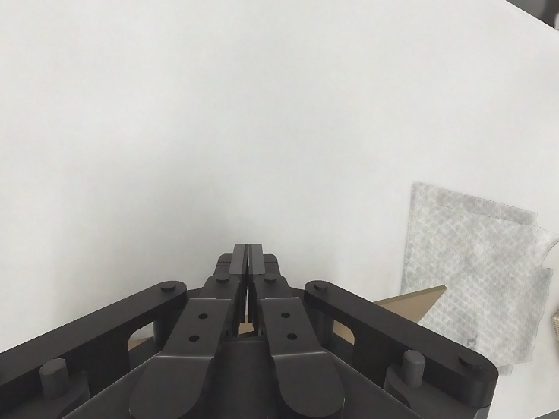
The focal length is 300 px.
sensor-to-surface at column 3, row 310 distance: 20.0 centimeters
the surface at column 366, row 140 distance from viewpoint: 31.0 centimeters
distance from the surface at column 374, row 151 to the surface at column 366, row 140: 1.5 centimeters
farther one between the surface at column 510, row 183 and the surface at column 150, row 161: the surface at column 510, row 183
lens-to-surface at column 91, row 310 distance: 22.1 centimeters
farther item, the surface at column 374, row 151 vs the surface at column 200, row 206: the surface at column 374, row 151
